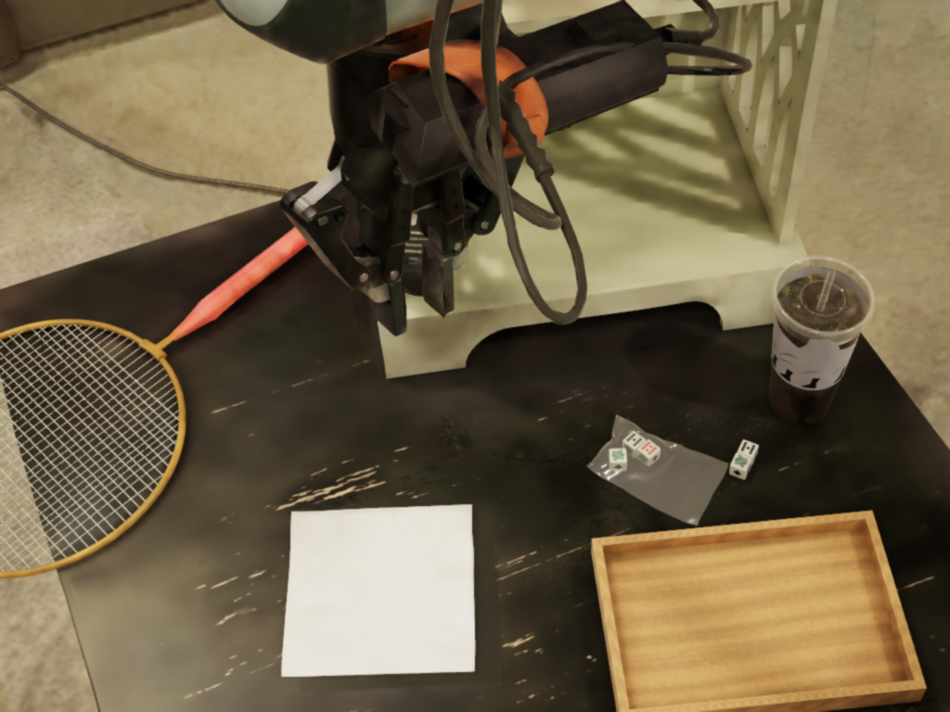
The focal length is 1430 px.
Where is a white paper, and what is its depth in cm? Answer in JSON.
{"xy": [394, 608], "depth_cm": 125.6}
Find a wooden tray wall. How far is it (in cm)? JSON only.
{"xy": [688, 535], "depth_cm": 126.2}
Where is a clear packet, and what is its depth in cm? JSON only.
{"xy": [642, 458], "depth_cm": 132.6}
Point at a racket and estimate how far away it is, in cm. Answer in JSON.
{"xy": [200, 312], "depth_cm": 145.0}
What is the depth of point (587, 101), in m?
0.612
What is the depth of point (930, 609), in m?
1.237
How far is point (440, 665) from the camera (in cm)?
122.1
